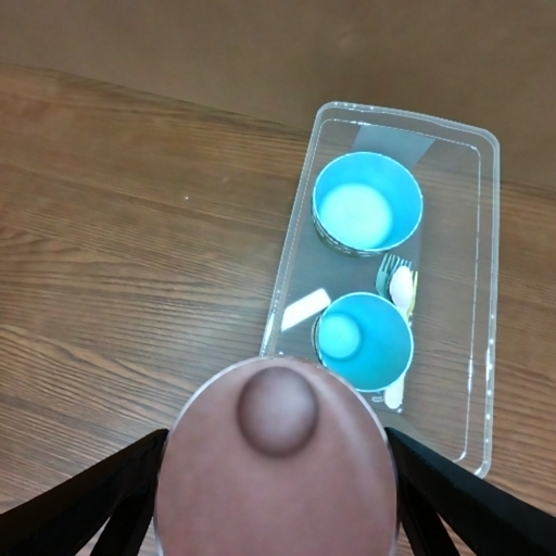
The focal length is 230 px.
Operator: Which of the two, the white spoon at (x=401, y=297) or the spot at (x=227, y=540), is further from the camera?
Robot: white spoon at (x=401, y=297)
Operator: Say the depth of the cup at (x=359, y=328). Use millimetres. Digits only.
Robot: 257
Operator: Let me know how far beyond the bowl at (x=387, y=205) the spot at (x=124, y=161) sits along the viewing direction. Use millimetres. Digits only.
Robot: 44
